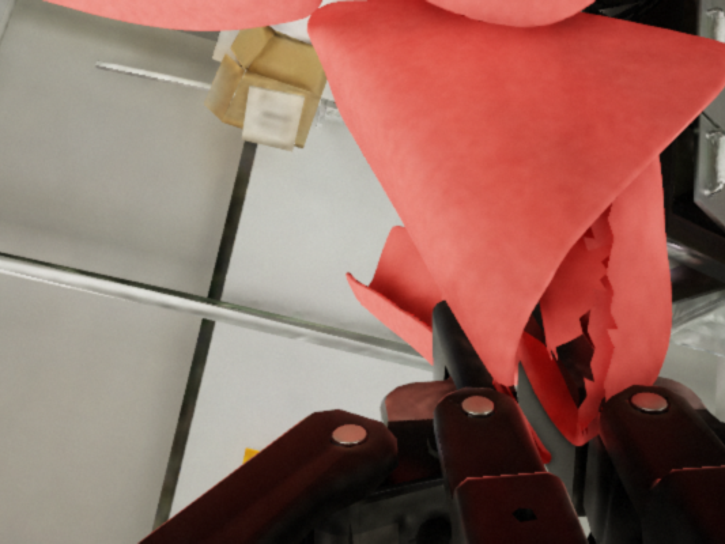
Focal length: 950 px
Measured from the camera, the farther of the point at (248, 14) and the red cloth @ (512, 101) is the point at (248, 14).
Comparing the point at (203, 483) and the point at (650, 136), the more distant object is the point at (203, 483).
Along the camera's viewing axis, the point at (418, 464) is 12 centimeters out.
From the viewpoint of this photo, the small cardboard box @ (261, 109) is 192 centimeters away.
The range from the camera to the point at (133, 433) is 207 centimeters.
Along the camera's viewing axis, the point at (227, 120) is 198 centimeters out.
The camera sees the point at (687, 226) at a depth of 188 centimeters.
